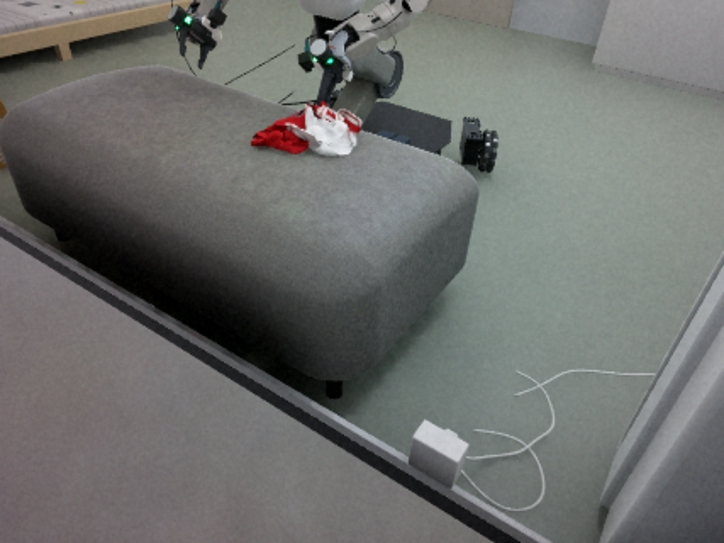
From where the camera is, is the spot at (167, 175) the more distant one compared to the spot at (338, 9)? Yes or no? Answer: no
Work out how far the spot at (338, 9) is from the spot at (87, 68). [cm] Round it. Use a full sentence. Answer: The segment joining the spot at (338, 9) and the spot at (87, 68) has a length of 182 cm.
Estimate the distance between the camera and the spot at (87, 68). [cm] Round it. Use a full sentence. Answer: The camera sees the spot at (87, 68) at a depth of 264 cm.
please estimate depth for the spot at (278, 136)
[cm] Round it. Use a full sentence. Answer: The spot at (278, 136) has a depth from the camera of 116 cm.
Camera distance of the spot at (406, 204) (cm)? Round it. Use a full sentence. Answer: The spot at (406, 204) lies at roughly 104 cm from the camera.
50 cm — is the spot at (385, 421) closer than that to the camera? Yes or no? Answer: no
